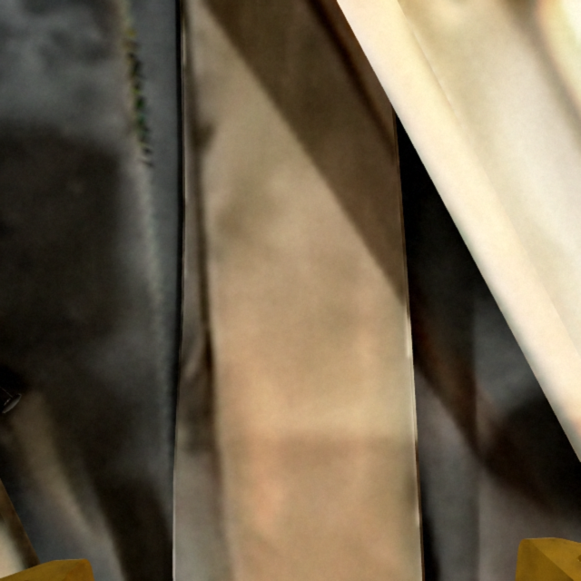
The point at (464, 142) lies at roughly 9.1 centimetres from the camera.
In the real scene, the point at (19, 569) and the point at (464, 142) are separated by 11.3 centimetres, point to point.
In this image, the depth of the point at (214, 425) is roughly 12.5 centimetres.
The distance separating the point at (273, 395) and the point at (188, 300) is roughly 2.6 centimetres.
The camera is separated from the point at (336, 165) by 12.1 centimetres.
